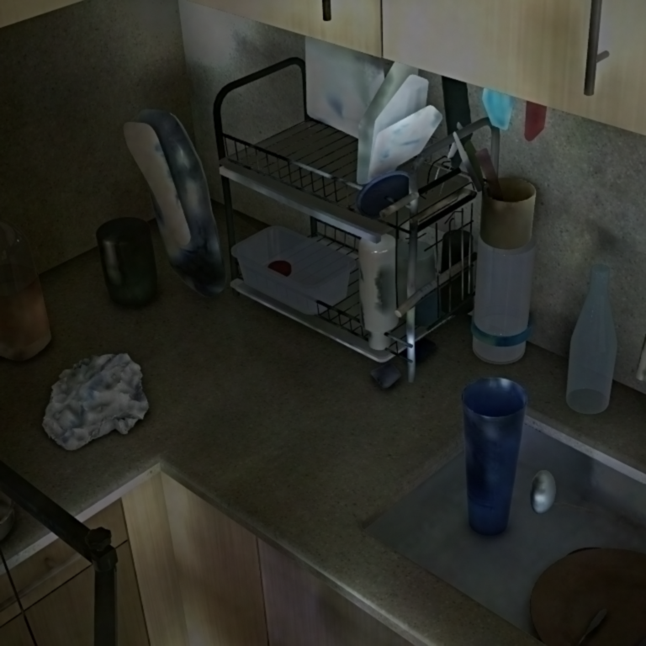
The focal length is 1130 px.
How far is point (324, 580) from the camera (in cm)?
156.3
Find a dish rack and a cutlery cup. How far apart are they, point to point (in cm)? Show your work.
Dish rack: at (326, 191), depth ≈ 187.3 cm
Cutlery cup: at (495, 218), depth ≈ 177.5 cm
Offset across the image ≈ 27.0 cm
Depth offset = 187.3 − 177.5 = 9.8 cm
Distance = √(offset across the image² + depth offset²) = √(27.0² + 9.8²) = 28.7 cm
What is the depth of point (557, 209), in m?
1.794
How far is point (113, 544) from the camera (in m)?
1.818
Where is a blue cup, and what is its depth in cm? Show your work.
Pixel: (496, 472)
Edges: (465, 456), (518, 456)
Size in pixels = 518 − 465 = 53 px
Physical size ≈ 7.9 cm
Distance = focal length × physical size ÷ size in pixels = 1130 × 7.9 ÷ 53 = 168.4 cm
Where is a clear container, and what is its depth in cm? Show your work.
Pixel: (319, 267)
Edges: (236, 243), (346, 293)
Size in pixels = √((346 − 236)² + (293 − 243)²) = 121 px
Physical size ≈ 22.8 cm
Distance = focal length × physical size ÷ size in pixels = 1130 × 22.8 ÷ 121 = 212.9 cm
